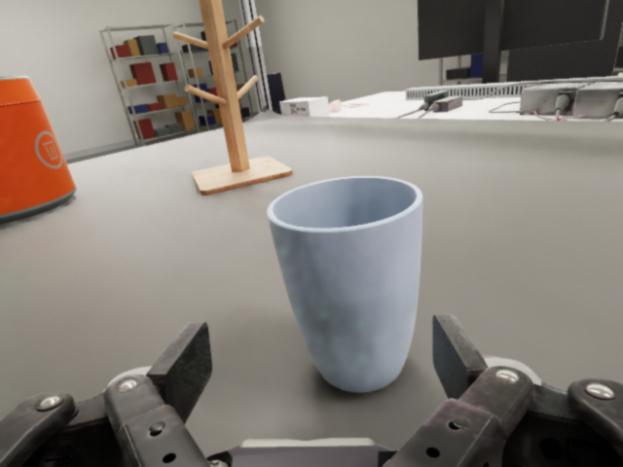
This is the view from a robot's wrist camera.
deeper object, the wooden mug rack at [226, 90] vs the light blue cup at [359, 297]	the wooden mug rack
deeper object, the white box at [299, 108] vs pixel [294, 144]	the white box at [299, 108]
deeper object, pixel [358, 156] vs pixel [452, 19]	pixel [452, 19]
deeper object, pixel [42, 217] vs pixel [523, 7]	pixel [523, 7]
deeper object, pixel [244, 21] vs pixel [95, 402]	pixel [244, 21]
